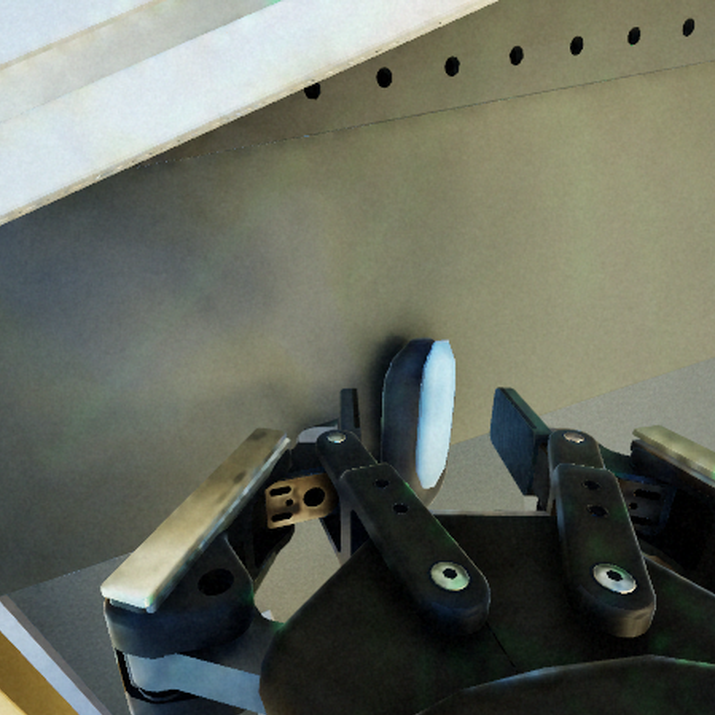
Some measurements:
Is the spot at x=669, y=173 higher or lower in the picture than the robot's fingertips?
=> In the picture, the spot at x=669, y=173 appears higher than the robot's fingertips.
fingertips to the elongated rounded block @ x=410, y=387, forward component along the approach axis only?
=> About 0.9 in.
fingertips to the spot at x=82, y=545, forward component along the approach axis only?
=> About 0.2 in.
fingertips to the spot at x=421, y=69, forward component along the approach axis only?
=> About 1.1 in.
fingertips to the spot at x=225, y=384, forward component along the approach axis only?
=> About 0.9 in.
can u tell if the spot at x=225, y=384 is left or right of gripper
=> From what I can see, left.
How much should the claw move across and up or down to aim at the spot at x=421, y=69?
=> Adjust 0.2 in to the left and 4.5 in up.
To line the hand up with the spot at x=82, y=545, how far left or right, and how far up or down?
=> Move the gripper 5.8 in to the left and 2.8 in down.
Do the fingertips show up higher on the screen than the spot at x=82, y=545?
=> Yes.
